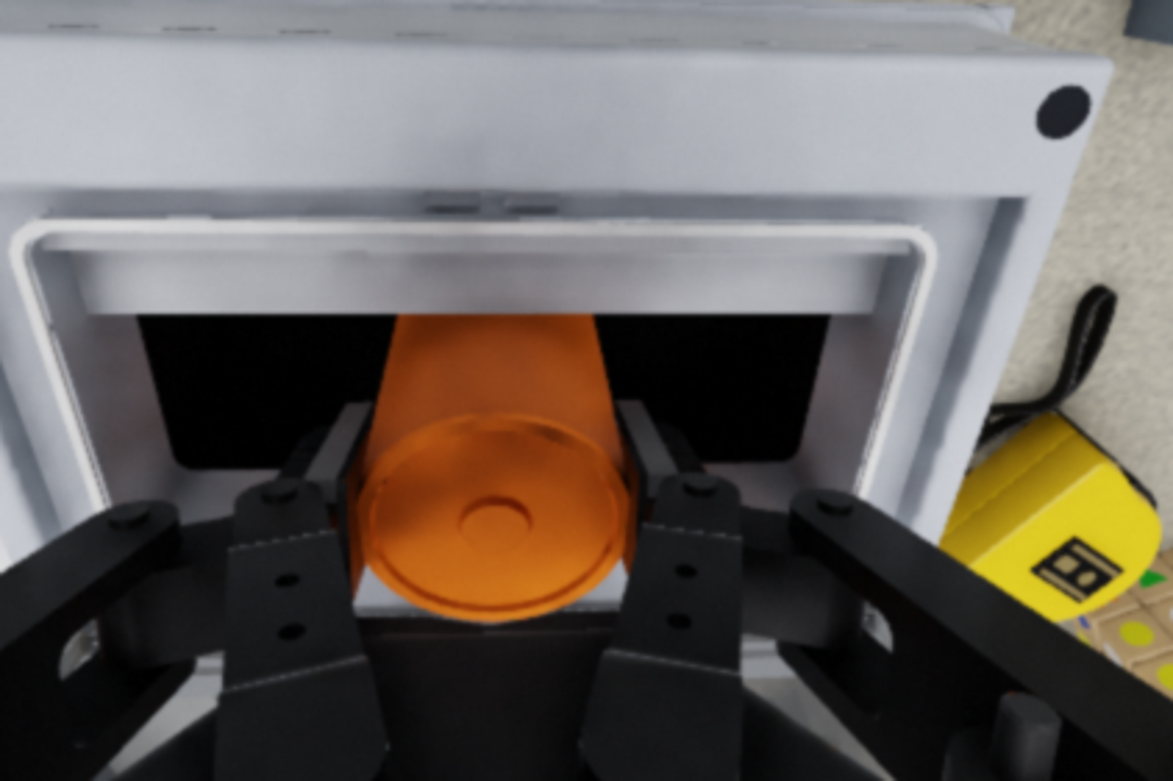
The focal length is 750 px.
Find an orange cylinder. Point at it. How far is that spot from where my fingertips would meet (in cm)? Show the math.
Where the fingertips would meet: pixel (494, 458), depth ≈ 15.2 cm
Orange cylinder: pixel (457, 496), depth ≈ 12.6 cm
Ahead = object depth - fingertip depth = 12.6 - 15.2 = -2.6 cm
Right of the fingertips ≈ -0.5 cm
Down from the fingertips ≈ 0.2 cm
Straight-line distance = √(ahead² + right² + down²) = √((-2.6)² + (-0.5)² + 0.2²) = 2.7 cm
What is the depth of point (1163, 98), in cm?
21.5
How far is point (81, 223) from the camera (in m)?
0.12
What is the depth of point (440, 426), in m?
0.12
